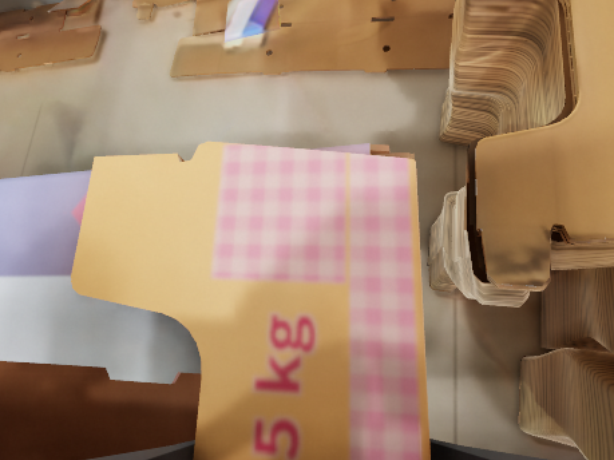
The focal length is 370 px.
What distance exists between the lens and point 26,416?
0.842 ft

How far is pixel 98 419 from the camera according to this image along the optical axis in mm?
243

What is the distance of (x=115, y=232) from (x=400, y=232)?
11.1 cm

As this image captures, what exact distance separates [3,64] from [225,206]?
99.0 centimetres

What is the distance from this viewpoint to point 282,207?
0.465 ft

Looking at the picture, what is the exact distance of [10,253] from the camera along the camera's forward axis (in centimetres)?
19.2

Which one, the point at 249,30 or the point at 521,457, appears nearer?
the point at 521,457

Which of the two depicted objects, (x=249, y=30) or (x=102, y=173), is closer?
(x=102, y=173)

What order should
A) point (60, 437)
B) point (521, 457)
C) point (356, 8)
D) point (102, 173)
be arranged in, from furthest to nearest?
point (356, 8), point (60, 437), point (102, 173), point (521, 457)

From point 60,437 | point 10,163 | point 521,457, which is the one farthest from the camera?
point 10,163

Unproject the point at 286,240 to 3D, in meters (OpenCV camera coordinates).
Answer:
(-0.007, 0.004, 0.138)

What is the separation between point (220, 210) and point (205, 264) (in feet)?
0.070

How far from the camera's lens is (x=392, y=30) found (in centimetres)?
59.3

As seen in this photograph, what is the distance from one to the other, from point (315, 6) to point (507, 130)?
435mm

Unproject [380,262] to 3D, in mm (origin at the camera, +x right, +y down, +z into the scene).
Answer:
(26, 12, 131)

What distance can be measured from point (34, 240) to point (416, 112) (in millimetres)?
514

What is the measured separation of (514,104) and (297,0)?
18.51 inches

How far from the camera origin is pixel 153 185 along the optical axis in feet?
0.500

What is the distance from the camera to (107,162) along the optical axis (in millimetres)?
159

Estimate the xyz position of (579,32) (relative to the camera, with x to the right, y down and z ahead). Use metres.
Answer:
(0.170, -0.123, 0.231)

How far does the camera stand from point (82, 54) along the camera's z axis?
2.524 ft

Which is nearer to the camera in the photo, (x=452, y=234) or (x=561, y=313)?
(x=452, y=234)

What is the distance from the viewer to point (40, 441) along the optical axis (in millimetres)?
249
